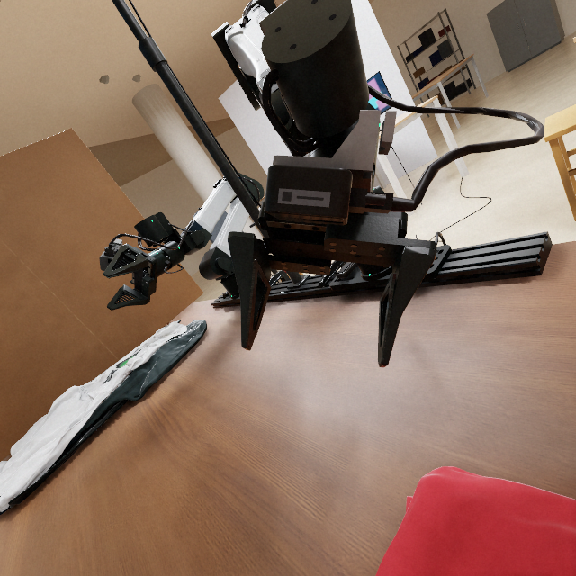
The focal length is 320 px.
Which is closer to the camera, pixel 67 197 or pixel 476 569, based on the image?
pixel 476 569

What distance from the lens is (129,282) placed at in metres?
1.248

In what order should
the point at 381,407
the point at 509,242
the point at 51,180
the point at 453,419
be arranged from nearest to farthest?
the point at 453,419 → the point at 381,407 → the point at 509,242 → the point at 51,180

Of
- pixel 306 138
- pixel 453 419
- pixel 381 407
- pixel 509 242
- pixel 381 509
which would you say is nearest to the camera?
pixel 381 509

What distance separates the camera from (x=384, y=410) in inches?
12.18

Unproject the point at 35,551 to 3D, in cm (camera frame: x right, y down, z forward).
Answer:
(-36.6, 38.1, 46.2)

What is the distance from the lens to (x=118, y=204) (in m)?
1.250

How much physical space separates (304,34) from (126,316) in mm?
1251

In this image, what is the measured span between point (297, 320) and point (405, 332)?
0.245 m

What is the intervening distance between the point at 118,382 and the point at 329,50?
80.5 cm

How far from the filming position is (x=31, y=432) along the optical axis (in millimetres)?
875

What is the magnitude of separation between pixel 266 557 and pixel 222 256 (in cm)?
67.0

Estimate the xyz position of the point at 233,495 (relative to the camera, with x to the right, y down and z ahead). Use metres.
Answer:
(-0.057, 0.216, 0.331)

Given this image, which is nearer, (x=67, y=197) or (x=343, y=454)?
(x=343, y=454)

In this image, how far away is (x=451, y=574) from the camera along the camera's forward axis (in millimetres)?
144

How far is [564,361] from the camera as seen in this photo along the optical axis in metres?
0.249

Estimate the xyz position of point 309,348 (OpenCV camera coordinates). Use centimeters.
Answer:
(3.3, 9.3, 49.0)

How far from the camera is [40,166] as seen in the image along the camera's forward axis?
112.0 cm

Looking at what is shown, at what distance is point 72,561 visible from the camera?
0.394 meters

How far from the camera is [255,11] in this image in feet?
1.321

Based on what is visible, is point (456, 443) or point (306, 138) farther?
point (306, 138)

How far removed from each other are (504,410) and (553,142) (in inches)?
67.87

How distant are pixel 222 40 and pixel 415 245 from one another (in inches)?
16.22
